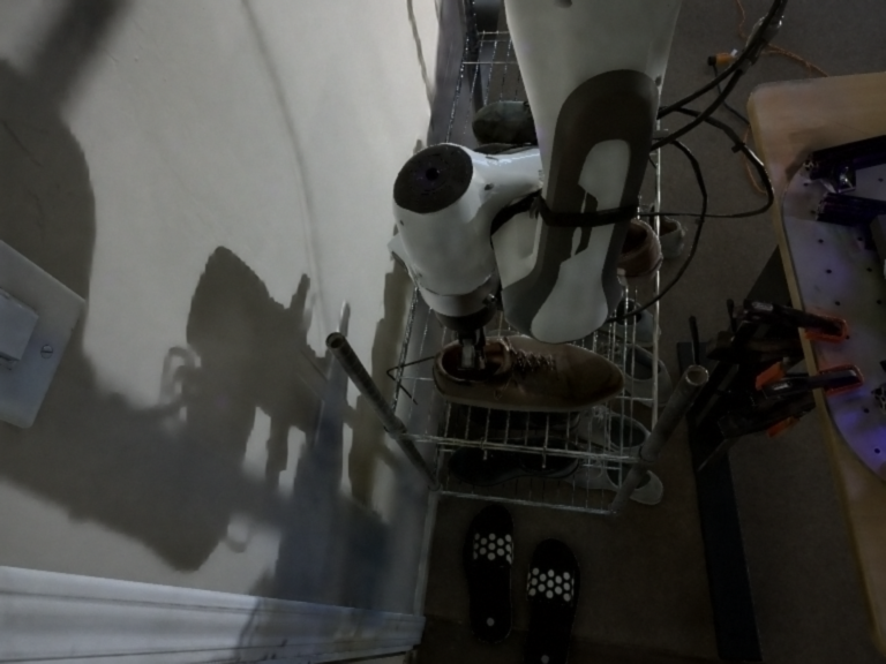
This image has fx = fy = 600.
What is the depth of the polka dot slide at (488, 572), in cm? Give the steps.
Real span ≈ 10.2 cm
Endpoints: (465, 572), (511, 573)
Apparent span = √((511 − 465)² + (573 − 572)²) = 46 px
Depth = focal length × real span / apparent span = 600 × 10.2 / 46 = 133.0 cm
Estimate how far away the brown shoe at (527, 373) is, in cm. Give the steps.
Real span ≈ 27.4 cm
Endpoints: (432, 373), (622, 373)
Apparent span = 622 − 432 = 190 px
Depth = focal length × real span / apparent span = 600 × 27.4 / 190 = 86.5 cm
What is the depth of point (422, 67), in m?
1.142
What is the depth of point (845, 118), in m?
0.755
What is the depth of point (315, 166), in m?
0.683
